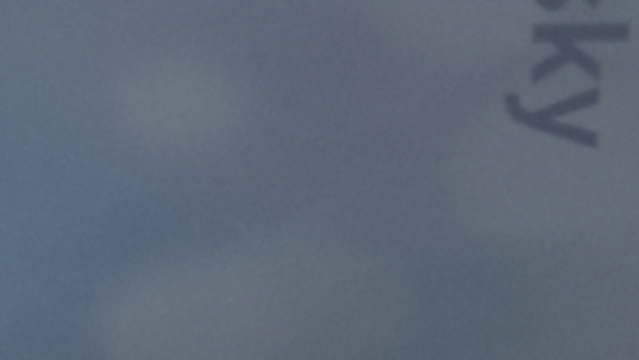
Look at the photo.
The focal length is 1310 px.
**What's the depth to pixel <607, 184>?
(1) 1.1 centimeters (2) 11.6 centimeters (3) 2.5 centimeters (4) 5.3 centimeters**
(2) 11.6 centimeters

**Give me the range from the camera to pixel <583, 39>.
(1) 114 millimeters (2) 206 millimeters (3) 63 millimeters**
(1) 114 millimeters

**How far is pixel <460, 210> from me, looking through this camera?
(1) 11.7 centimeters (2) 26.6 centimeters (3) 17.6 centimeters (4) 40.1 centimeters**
(1) 11.7 centimeters

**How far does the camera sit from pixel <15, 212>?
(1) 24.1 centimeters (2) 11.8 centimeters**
(2) 11.8 centimeters

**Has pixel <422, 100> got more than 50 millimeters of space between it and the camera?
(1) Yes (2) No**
(1) Yes

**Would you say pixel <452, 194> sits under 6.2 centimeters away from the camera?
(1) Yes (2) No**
(2) No

